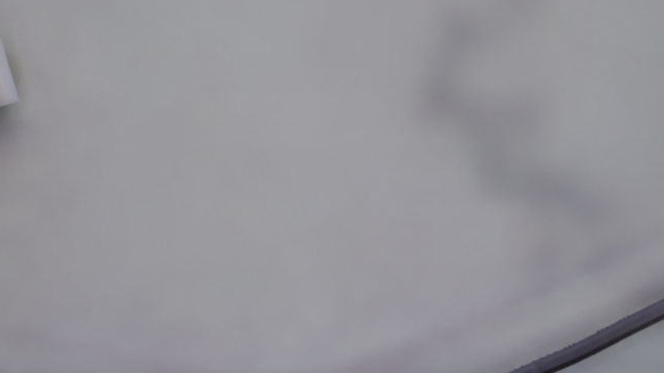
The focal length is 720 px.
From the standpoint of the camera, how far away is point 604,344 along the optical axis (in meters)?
0.13

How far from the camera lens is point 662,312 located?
128 mm

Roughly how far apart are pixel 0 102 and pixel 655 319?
120mm

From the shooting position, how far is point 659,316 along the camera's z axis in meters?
0.13

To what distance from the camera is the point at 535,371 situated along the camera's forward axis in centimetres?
12.6

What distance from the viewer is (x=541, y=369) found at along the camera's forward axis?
12.6 centimetres

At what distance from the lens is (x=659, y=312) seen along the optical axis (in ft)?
0.42

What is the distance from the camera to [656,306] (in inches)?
5.08

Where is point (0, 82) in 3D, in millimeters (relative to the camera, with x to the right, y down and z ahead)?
(-55, -17, 121)

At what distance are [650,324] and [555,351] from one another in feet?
0.06

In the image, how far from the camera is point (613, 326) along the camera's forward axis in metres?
0.13

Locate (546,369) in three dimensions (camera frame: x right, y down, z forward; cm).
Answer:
(3.8, 3.2, 12.6)

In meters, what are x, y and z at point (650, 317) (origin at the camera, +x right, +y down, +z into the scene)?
(0.057, 0.023, 0.128)

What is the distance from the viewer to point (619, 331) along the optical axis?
128 millimetres
